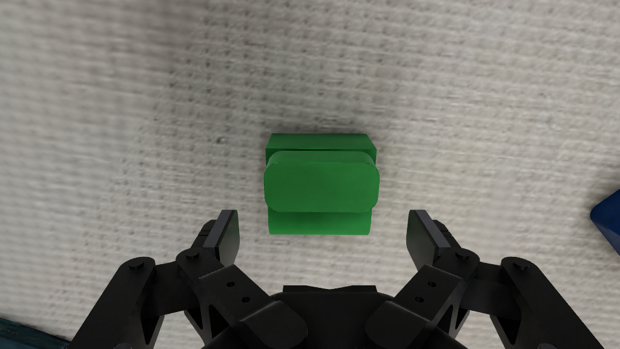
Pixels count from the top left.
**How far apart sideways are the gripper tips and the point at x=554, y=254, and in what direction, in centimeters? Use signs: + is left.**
-17.9

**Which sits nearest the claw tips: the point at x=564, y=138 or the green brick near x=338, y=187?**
green brick near x=338, y=187

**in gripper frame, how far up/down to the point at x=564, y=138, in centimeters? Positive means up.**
+2.8

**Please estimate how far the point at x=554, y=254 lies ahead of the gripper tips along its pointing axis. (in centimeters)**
6.5

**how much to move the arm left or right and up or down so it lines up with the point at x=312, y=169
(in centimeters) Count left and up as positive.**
[+0.5, +2.6]

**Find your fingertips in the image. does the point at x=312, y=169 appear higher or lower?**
higher

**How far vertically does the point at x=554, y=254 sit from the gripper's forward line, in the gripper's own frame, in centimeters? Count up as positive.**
-6.3

